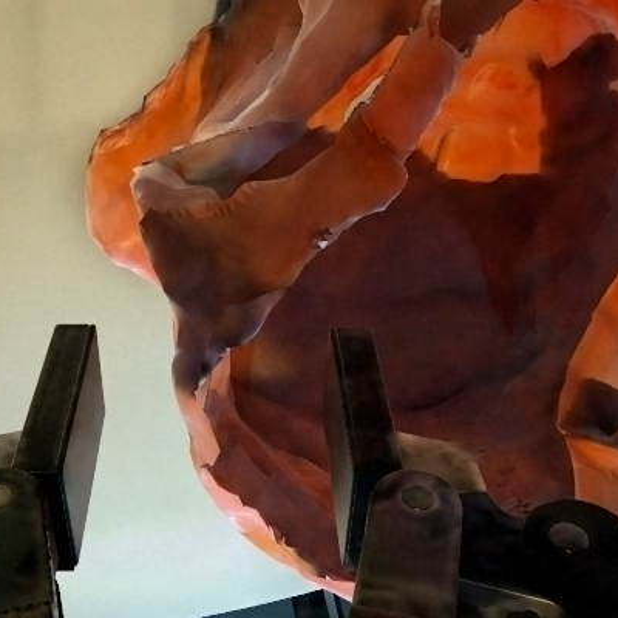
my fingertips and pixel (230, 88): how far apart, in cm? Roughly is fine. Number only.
13
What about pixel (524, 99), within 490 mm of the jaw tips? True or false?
True.
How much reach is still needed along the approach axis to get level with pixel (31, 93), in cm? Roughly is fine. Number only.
15
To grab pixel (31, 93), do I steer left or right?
left
